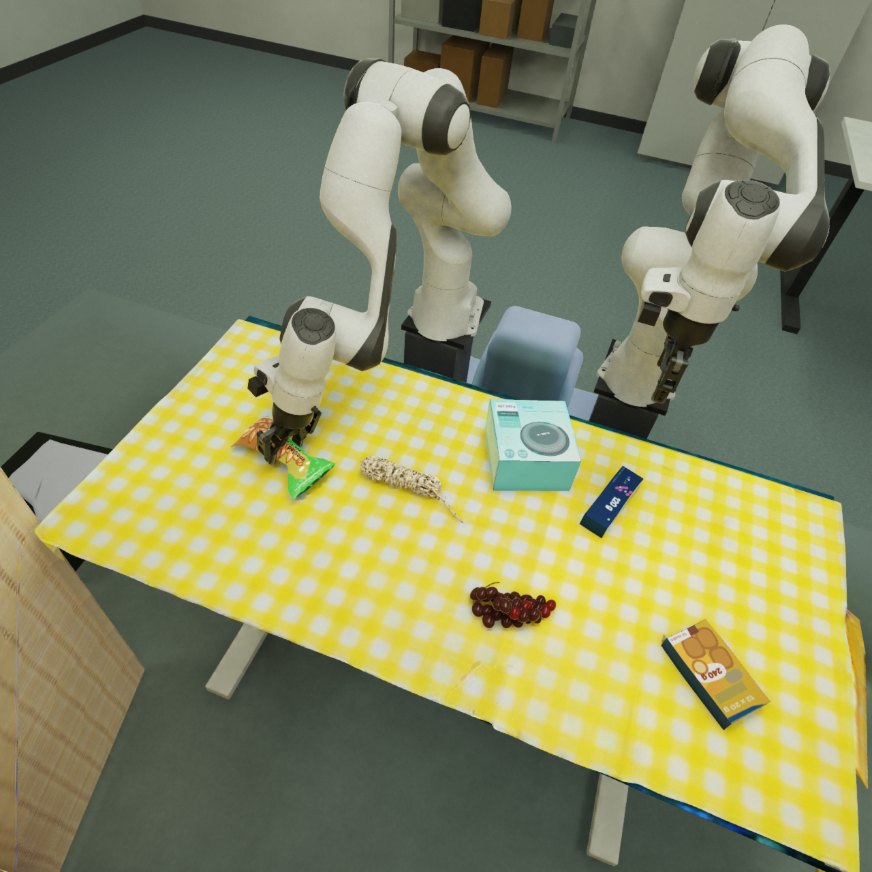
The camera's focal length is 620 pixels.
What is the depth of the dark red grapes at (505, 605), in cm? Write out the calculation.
True size ≈ 14.4 cm
Opposite edges: (473, 604), (555, 607)
Apparent size = √((555 − 473)² + (607 − 604)²) = 82 px
Depth = focal length × true size / apparent size = 620 × 14.4 / 82 = 108.9 cm
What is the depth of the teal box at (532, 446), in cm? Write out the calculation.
True size ≈ 18.7 cm
Opposite edges: (532, 400), (532, 491)
Apparent size = 491 − 400 = 91 px
Depth = focal length × true size / apparent size = 620 × 18.7 / 91 = 127.4 cm
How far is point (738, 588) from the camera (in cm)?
113.2
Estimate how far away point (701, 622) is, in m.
1.051
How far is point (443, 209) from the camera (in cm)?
129.2
